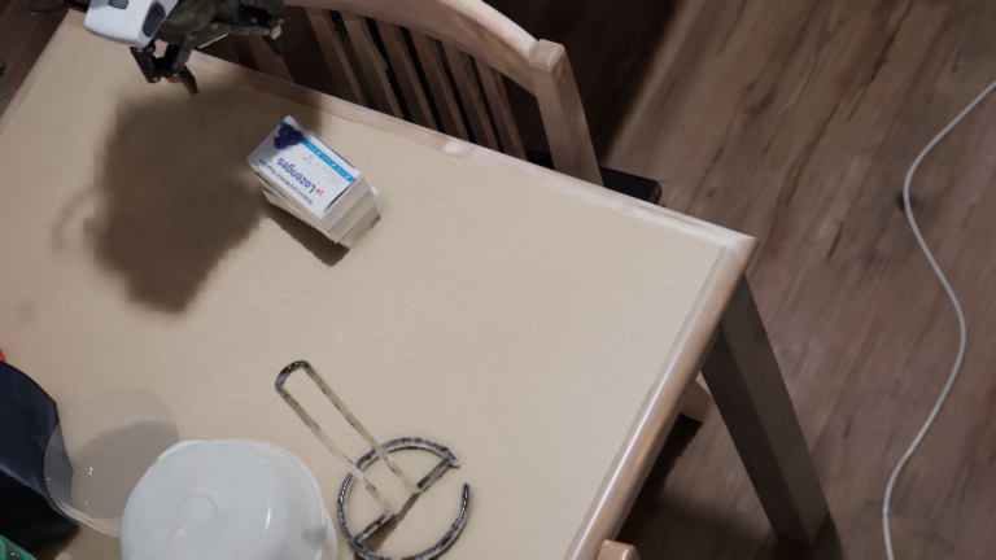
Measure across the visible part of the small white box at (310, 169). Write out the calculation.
Physical span ≈ 7.1 cm
Edge pixels: (286, 198), (330, 146)
Span in the image = sqrt((330 - 286)^2 + (198 - 146)^2) = 68 px
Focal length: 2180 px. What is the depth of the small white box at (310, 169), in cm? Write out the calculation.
Depth = focal length * physical span / span in the image = 2180 * 7.1 / 68 = 227.6 cm
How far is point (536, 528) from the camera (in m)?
2.101
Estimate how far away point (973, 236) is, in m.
2.973
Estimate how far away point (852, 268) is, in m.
3.002
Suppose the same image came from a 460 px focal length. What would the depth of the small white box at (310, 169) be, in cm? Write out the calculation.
Depth = focal length * physical span / span in the image = 460 * 7.1 / 68 = 48.0 cm
